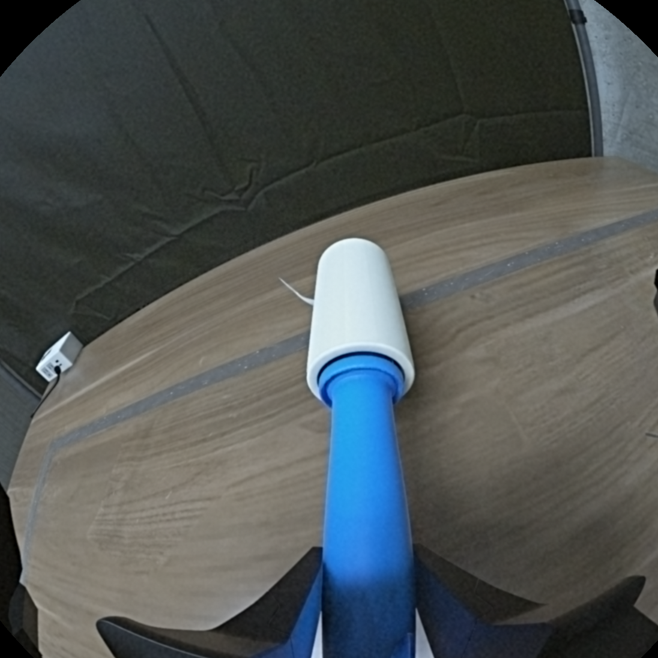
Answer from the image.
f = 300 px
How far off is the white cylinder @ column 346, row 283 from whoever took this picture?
Roughly 5.9 inches
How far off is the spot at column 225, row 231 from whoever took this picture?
Roughly 18.0 inches
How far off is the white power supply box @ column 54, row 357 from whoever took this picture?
Roughly 17.5 inches
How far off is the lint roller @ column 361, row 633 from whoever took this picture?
Roughly 2.0 inches
